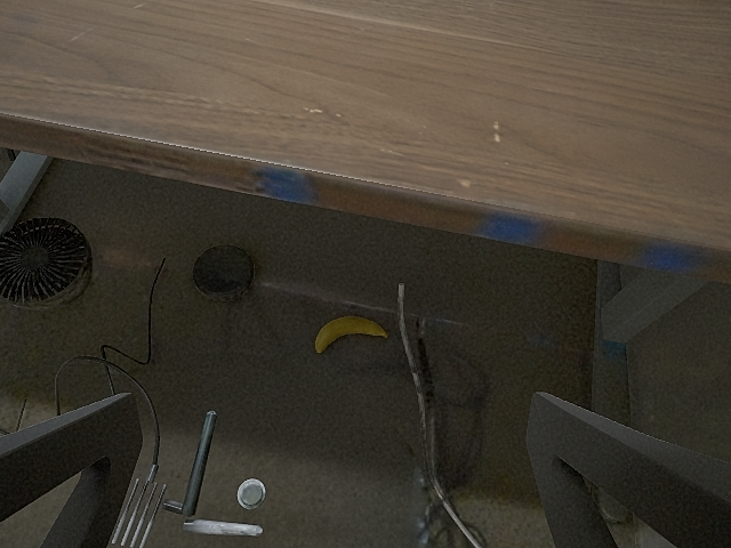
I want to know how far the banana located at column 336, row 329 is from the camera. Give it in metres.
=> 1.086
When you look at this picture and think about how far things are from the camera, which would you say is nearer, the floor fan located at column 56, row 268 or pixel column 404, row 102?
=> pixel column 404, row 102
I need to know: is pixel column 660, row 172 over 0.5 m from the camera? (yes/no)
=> no
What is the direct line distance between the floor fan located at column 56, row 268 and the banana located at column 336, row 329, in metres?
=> 0.600
